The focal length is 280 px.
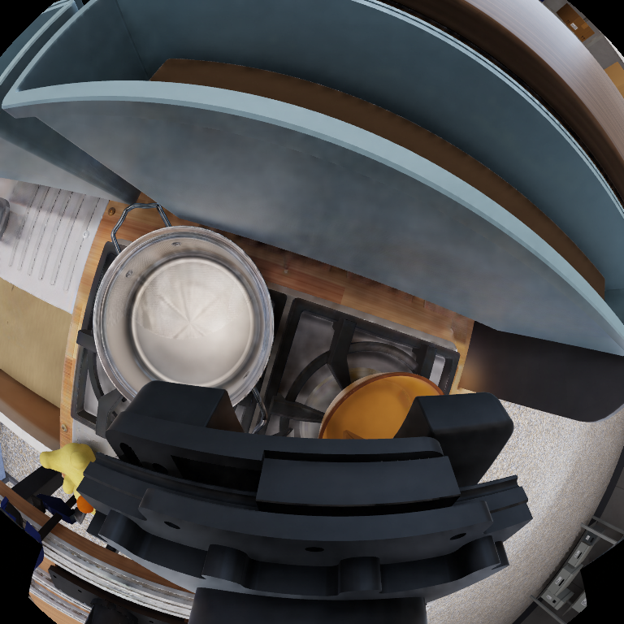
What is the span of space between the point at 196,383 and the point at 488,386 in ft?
0.691

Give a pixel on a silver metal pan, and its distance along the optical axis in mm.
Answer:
(156,308), 148 mm

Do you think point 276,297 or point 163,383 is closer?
point 163,383

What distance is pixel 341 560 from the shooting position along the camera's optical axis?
0.029 meters

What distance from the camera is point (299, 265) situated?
196 mm

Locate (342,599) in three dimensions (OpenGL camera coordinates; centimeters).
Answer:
(0.5, -4.8, -2.8)

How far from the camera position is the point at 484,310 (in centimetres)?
12.3

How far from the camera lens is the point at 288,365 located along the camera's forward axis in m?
0.181

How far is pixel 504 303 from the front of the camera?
0.093 metres

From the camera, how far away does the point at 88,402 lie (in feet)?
0.504

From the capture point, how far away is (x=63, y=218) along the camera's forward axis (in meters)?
0.160

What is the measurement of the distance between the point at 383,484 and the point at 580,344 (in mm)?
147

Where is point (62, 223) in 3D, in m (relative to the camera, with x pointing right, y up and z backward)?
(-0.212, 0.076, -0.160)

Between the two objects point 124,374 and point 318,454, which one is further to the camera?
point 124,374

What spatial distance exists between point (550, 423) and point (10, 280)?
1.761m

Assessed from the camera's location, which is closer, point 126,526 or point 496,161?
point 126,526

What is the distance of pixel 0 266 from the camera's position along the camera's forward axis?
143 millimetres

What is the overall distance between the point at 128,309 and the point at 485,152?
18.8 centimetres
